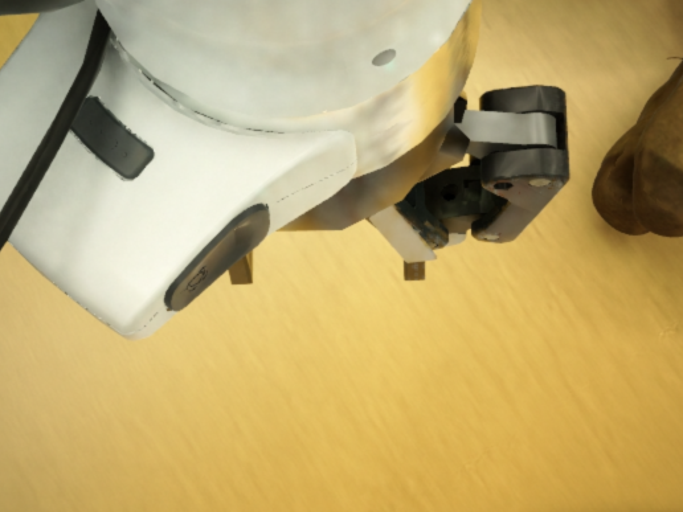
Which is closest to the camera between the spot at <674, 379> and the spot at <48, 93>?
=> spot at <48, 93>
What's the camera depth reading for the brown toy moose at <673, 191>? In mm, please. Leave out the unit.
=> 825
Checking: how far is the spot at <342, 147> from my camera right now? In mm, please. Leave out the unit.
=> 502
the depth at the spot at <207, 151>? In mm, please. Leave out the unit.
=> 500
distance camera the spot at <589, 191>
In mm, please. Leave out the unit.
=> 886
